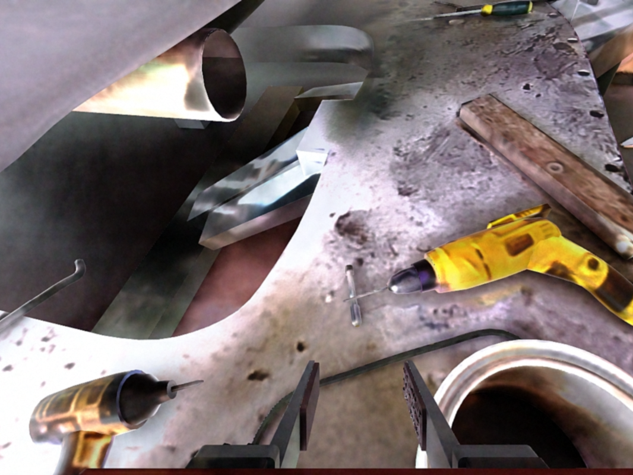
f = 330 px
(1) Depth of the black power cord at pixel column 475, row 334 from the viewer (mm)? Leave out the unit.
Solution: 384
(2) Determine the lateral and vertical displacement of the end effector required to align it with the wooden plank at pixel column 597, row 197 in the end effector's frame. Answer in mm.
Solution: right by 328, up by 137
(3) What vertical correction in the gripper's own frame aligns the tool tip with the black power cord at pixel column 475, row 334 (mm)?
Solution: down by 29
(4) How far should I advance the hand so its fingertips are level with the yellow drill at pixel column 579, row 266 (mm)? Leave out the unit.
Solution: 181
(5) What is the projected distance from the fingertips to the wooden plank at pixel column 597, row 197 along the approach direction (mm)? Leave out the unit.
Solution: 251
